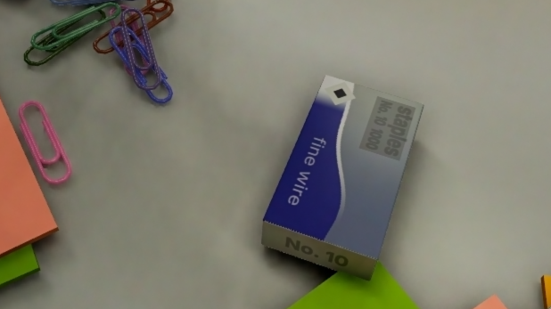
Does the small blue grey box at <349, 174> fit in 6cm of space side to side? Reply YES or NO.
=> YES
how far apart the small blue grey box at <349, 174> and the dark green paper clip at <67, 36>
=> 9.7cm
